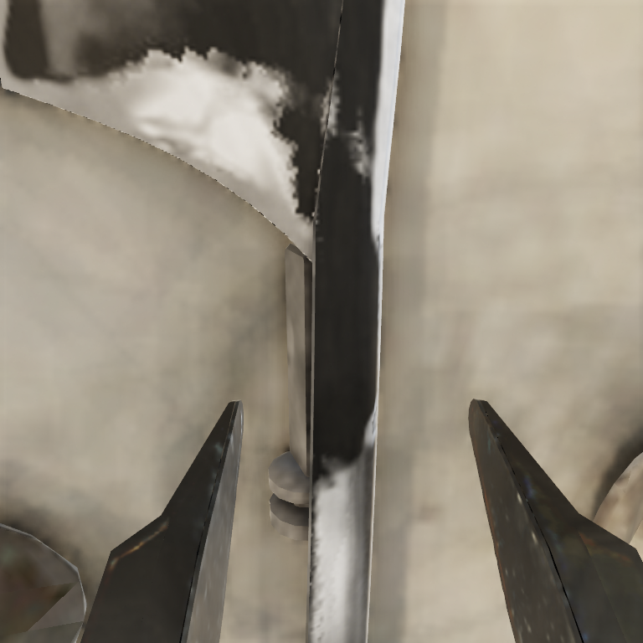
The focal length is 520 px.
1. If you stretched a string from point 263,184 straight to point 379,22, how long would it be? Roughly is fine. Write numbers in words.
Three centimetres.
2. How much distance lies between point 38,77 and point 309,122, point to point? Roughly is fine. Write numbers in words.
Four centimetres.
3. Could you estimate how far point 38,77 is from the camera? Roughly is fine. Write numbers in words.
Seven centimetres.
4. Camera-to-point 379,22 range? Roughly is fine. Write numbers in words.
Eight centimetres.
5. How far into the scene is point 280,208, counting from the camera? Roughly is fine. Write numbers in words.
Nine centimetres.
